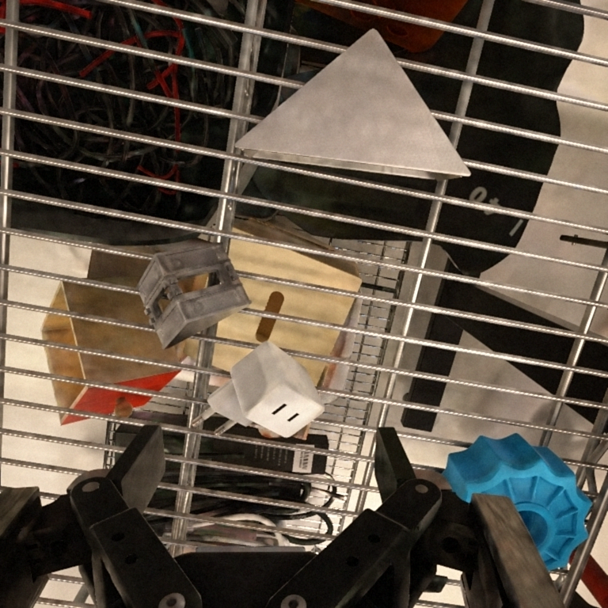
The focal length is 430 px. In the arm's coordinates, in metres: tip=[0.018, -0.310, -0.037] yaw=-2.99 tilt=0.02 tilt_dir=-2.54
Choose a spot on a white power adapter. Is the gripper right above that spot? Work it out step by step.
White power adapter: pixel (252, 389)
Going straight down, the gripper lands at: (274, 408)
Error right in the picture ≈ -0.011 m
Error up in the picture ≈ 0.009 m
Picture right, in the arm's axes = (cos(yaw), sin(yaw)) = (cos(-2.99), sin(-2.99)) = (-0.989, -0.151)
Picture up, in the arm's axes = (-sin(yaw), cos(yaw)) = (0.151, -0.989)
Move = error right × picture right + error up × picture up = -0.011 × (-0.989, -0.151) + 0.009 × (0.151, -0.989) = (0.012, -0.007) m
Target = tip + move = (0.018, -0.310) + (0.012, -0.007) = (0.030, -0.317) m
Length of the move = √(0.012² + (-0.007)²) = 0.014 m
Lined up (within 0.02 m)? 0.014 < 0.02, so yes
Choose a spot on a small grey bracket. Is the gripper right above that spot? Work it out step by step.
Small grey bracket: pixel (182, 317)
Going straight down, the gripper lands at: (274, 408)
Error right in the picture ≈ -0.044 m
Error up in the picture ≈ 0.044 m
Picture right, in the arm's axes = (cos(yaw), sin(yaw)) = (cos(-2.99), sin(-2.99)) = (-0.989, -0.151)
Picture up, in the arm's axes = (-sin(yaw), cos(yaw)) = (0.151, -0.989)
Move = error right × picture right + error up × picture up = -0.044 × (-0.989, -0.151) + 0.044 × (0.151, -0.989) = (0.050, -0.037) m
Target = tip + move = (0.018, -0.310) + (0.050, -0.037) = (0.068, -0.347) m
Length of the move = √(0.050² + (-0.037)²) = 0.062 m
Lined up (within 0.02 m)? 0.062 ≥ 0.02, so no
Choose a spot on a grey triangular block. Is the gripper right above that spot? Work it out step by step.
Grey triangular block: pixel (390, 118)
Going straight down, the gripper lands at: (274, 408)
Error right in the picture ≈ 0.052 m
Error up in the picture ≈ 0.134 m
Picture right, in the arm's axes = (cos(yaw), sin(yaw)) = (cos(-2.99), sin(-2.99)) = (-0.989, -0.151)
Picture up, in the arm's axes = (-sin(yaw), cos(yaw)) = (0.151, -0.989)
Move = error right × picture right + error up × picture up = 0.052 × (-0.989, -0.151) + 0.134 × (0.151, -0.989) = (-0.031, -0.140) m
Target = tip + move = (0.018, -0.310) + (-0.031, -0.140) = (-0.013, -0.450) m
Length of the move = √((-0.031)² + (-0.140)²) = 0.143 m
Lined up (within 0.02 m)? 0.143 ≥ 0.02, so no
